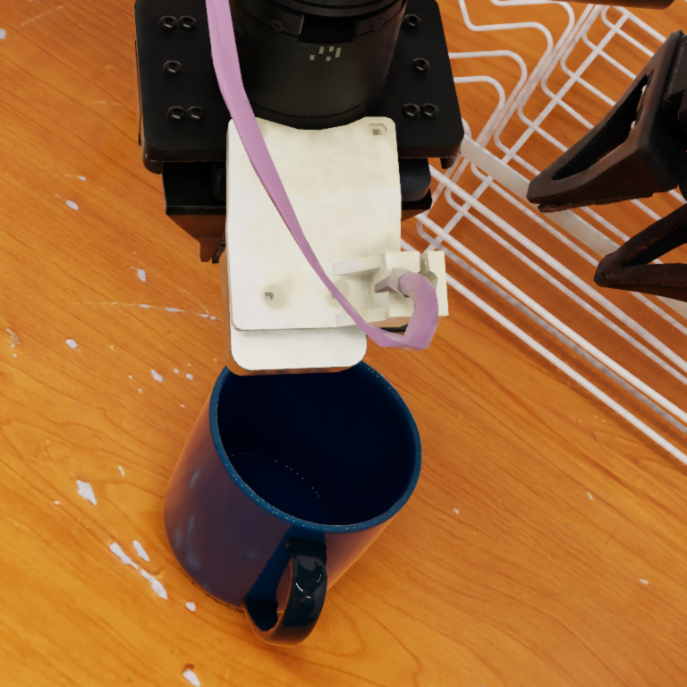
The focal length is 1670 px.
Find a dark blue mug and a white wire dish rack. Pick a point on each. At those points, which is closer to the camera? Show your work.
Dark blue mug: pixel (256, 523), depth ≈ 64.2 cm
White wire dish rack: pixel (491, 167), depth ≈ 74.6 cm
Depths: 64.2 < 74.6
Closer to the camera: dark blue mug
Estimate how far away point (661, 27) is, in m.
1.051
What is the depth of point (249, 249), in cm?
49.8
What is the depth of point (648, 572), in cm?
79.7
